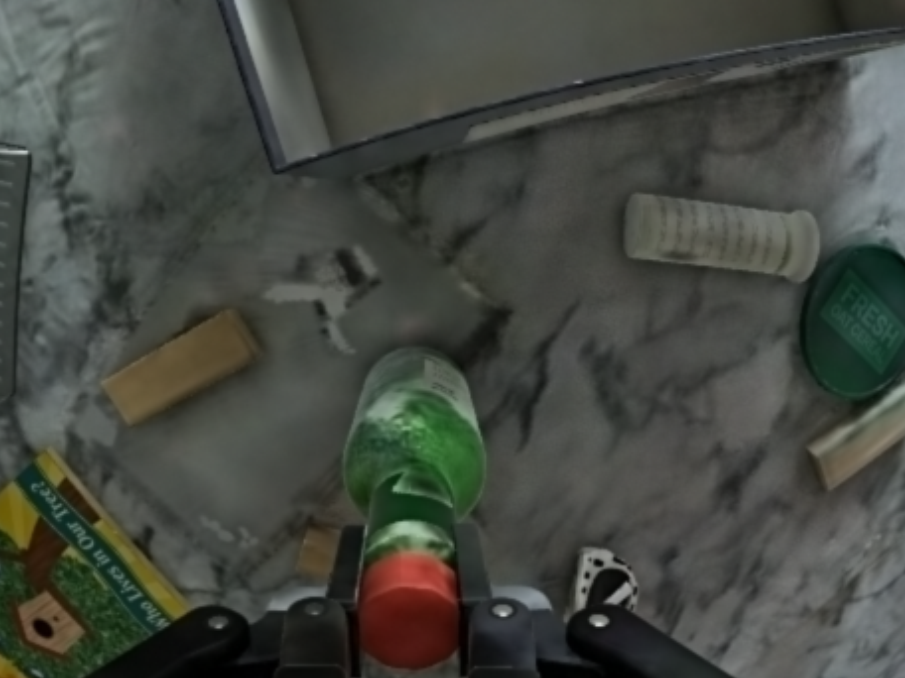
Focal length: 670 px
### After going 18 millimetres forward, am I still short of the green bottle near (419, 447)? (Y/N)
Y.

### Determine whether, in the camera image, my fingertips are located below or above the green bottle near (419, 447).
Below.

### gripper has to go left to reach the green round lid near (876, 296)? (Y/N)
N.

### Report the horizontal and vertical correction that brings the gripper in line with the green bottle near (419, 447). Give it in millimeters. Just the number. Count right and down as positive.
[+2, -17]

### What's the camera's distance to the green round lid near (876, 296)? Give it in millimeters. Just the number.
294

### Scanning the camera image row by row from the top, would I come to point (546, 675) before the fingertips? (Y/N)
N.

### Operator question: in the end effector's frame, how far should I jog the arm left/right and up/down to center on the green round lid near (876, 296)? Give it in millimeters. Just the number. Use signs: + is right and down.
[+243, -52]

